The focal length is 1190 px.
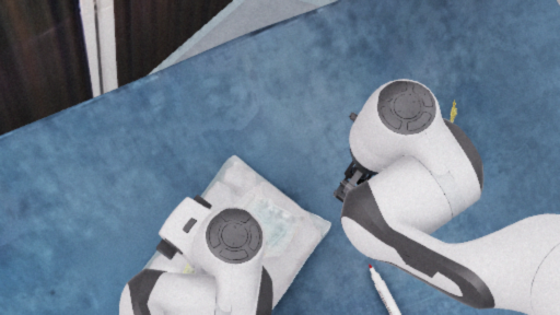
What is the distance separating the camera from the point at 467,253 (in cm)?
127.8

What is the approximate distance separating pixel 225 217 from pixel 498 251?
0.34 m

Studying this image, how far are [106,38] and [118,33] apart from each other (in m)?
0.05

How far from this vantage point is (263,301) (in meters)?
1.45

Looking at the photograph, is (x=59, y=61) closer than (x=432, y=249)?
No

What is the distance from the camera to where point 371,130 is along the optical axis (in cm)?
141.7

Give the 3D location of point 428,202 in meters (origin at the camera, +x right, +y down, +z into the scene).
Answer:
(0.174, 0.053, 1.398)

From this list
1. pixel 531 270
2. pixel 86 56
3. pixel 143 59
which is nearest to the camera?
pixel 531 270

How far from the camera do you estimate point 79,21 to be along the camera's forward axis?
6.583ft

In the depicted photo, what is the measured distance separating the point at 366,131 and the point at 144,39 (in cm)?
99.5

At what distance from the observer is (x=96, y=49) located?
2157 mm

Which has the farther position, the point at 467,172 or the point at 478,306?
the point at 467,172

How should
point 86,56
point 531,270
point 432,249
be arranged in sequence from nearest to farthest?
point 531,270 → point 432,249 → point 86,56

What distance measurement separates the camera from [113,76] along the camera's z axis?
2344 millimetres

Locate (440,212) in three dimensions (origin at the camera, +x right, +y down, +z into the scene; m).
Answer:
(0.190, 0.065, 1.408)

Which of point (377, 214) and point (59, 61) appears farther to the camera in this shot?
point (59, 61)

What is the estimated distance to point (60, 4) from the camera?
6.222 feet

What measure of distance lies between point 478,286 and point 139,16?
1110 mm

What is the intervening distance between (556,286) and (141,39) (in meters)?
1.30

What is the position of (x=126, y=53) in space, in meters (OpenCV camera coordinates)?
(-0.299, -0.203, 2.310)

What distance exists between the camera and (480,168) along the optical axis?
4.678 ft

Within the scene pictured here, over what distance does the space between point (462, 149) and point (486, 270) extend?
8.15 inches

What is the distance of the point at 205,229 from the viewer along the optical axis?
1422mm
